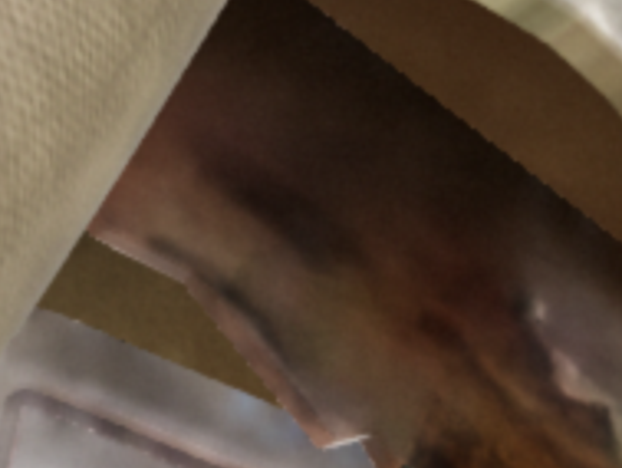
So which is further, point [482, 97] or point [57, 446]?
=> point [57, 446]
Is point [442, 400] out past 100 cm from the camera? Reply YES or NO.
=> NO.
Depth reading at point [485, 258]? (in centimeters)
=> 80.9
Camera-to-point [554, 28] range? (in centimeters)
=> 59.6
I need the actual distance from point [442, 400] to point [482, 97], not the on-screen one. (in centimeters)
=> 14.5
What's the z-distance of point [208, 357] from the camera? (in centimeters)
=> 116.1
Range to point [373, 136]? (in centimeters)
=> 80.1
